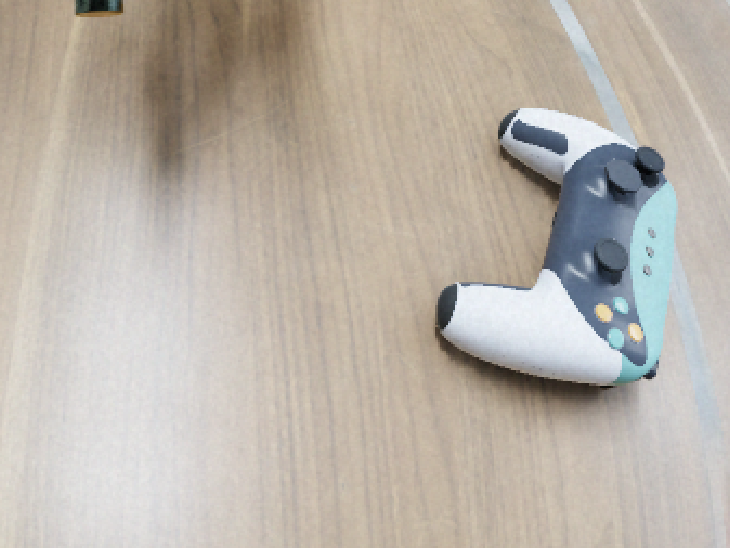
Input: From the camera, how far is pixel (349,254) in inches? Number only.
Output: 11.7
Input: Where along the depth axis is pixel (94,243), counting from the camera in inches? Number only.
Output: 10.6
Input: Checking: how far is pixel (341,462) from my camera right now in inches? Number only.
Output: 9.8
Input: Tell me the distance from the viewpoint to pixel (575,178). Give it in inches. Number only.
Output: 11.9
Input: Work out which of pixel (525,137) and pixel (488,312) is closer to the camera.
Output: pixel (488,312)
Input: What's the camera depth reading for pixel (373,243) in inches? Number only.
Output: 11.9
